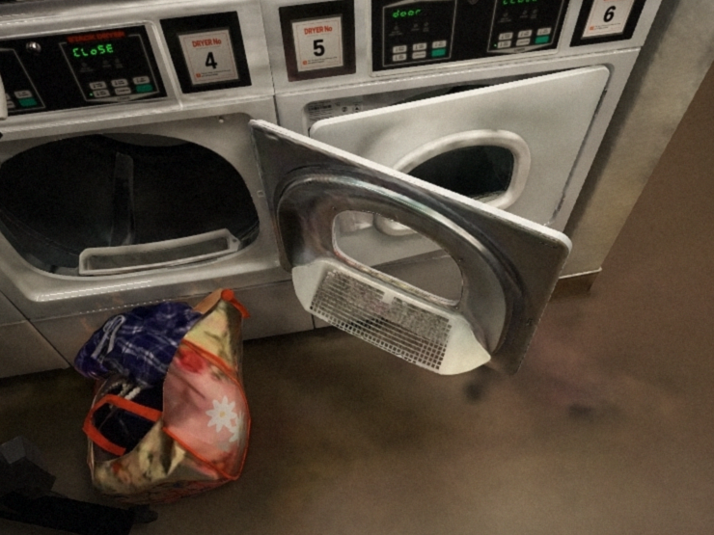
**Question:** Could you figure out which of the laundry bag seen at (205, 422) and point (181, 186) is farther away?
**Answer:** point (181, 186)

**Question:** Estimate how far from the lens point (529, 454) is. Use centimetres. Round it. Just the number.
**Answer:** 155

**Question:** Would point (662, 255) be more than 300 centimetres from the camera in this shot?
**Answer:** No

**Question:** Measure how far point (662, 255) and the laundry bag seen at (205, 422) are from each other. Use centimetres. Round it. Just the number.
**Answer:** 152

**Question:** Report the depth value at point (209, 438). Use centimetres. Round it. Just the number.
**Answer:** 136

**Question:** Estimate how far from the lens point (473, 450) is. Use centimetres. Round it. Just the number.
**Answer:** 156

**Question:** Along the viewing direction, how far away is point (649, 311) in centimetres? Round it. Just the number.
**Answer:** 179

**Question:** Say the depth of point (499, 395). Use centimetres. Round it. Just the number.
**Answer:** 165

